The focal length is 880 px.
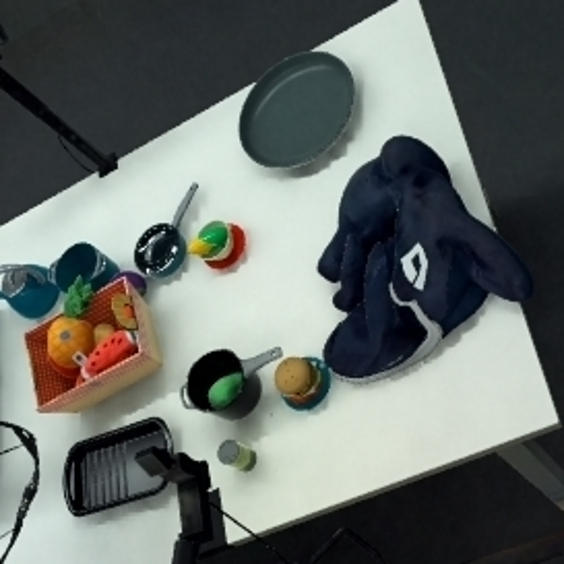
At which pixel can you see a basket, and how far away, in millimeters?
[81,397], 1717 millimeters

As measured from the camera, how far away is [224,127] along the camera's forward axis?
1.899 meters

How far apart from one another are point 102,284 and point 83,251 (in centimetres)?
10.0

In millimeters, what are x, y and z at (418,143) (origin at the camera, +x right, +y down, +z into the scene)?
(226, -226, 1496)

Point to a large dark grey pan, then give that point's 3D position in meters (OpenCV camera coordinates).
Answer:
(319,91), at (0.075, -0.366, 1.799)

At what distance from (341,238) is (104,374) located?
50.9 centimetres

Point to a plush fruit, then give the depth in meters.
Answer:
[67, 339], 1.679 meters

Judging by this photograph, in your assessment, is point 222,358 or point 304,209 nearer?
point 222,358

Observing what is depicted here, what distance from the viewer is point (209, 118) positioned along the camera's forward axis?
1.930m

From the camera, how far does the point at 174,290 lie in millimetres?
1787

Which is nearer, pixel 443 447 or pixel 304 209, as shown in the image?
pixel 443 447

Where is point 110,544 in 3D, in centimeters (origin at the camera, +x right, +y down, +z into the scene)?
(-32.2, 48.7, 161.4)

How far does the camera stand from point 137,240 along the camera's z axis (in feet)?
6.213

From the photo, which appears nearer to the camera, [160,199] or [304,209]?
[304,209]

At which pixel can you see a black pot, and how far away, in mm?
(251, 379), 1541 mm

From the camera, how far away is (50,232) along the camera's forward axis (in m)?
2.038

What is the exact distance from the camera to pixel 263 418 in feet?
5.121

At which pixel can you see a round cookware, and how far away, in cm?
(158,255), 180.4 cm

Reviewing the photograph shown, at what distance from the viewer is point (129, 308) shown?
175.0cm

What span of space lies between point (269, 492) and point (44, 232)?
0.886 m

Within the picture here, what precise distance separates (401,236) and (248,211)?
1.320 feet

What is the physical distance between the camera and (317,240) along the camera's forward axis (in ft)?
5.453
